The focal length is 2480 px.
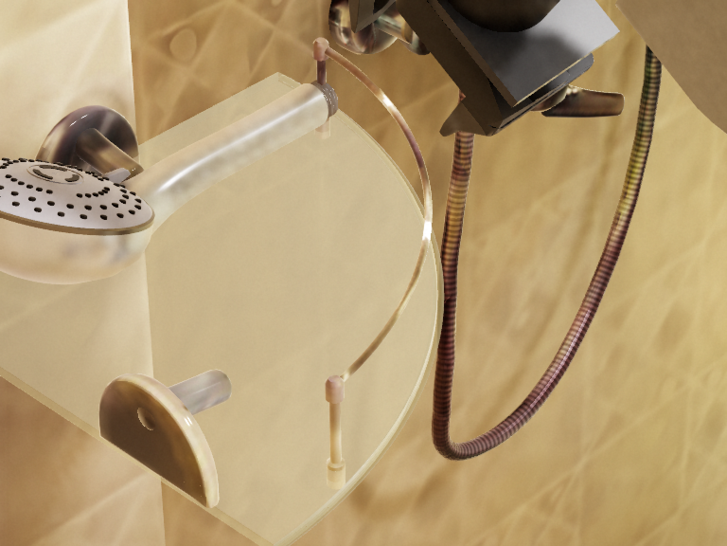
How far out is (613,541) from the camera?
2.177 meters

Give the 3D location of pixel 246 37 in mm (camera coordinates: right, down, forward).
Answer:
(-72, -145, 1528)

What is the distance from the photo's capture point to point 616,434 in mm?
2099

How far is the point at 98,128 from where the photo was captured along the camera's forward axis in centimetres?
121.8

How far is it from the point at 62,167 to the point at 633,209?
0.814 meters

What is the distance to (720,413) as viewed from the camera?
2229 millimetres

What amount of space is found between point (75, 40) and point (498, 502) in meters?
0.892

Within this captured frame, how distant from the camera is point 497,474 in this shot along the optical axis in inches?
77.86

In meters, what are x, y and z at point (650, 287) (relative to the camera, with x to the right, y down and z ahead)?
(0.236, 0.012, 2.037)

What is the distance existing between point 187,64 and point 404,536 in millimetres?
545

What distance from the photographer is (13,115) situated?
46.59 inches

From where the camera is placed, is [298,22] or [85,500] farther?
[298,22]

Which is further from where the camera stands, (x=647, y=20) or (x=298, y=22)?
(x=298, y=22)

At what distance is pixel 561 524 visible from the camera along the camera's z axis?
2093 millimetres

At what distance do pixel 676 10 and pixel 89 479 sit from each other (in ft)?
1.750

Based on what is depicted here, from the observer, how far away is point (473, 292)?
1.840 m

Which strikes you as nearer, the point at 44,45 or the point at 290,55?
the point at 44,45
